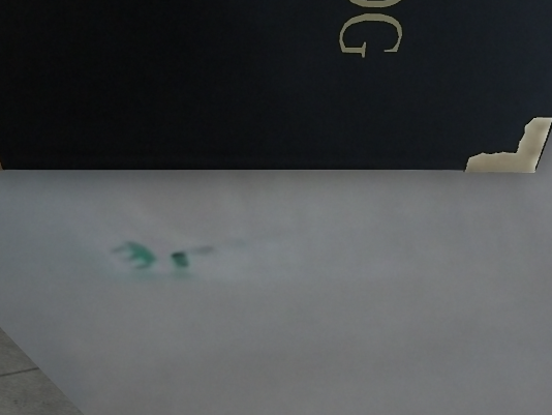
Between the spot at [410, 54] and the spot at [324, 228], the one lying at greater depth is the spot at [324, 228].
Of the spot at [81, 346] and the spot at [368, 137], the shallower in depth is the spot at [368, 137].
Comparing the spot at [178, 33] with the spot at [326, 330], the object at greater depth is the spot at [326, 330].
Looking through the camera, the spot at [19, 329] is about 33 centimetres away.
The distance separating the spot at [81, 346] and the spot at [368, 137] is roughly 20 centimetres.
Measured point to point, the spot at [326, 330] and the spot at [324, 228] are 8 centimetres apart.
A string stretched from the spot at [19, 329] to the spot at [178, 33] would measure 20 centimetres.
